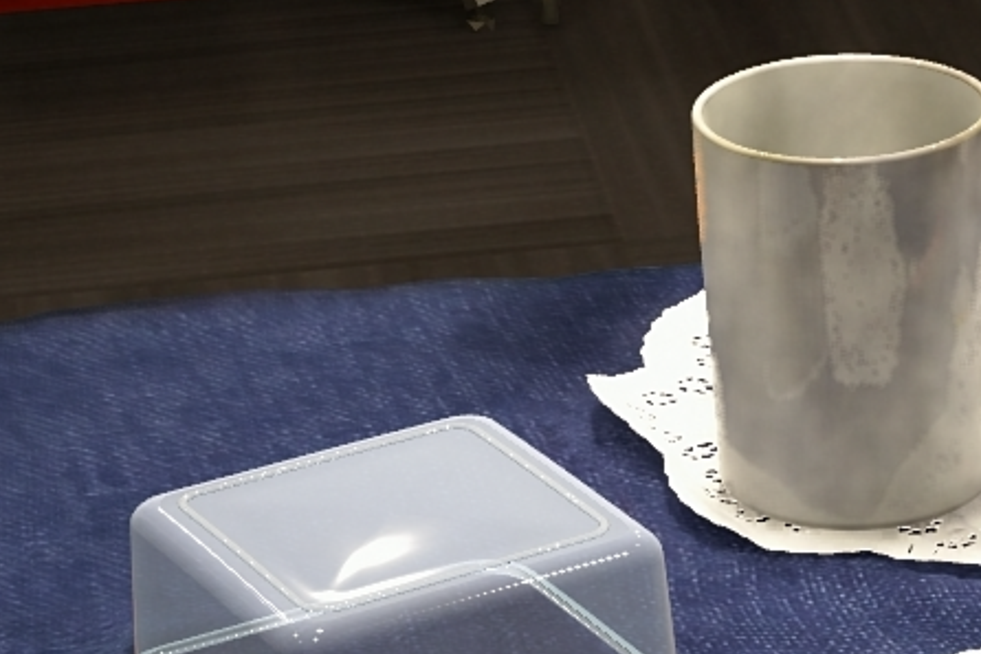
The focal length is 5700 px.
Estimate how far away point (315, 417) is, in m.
1.822
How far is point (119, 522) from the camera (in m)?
1.753
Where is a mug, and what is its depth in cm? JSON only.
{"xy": [874, 274], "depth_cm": 167.3}
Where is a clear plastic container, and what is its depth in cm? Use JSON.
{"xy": [452, 630], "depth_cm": 155.2}
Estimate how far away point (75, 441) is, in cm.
181.4
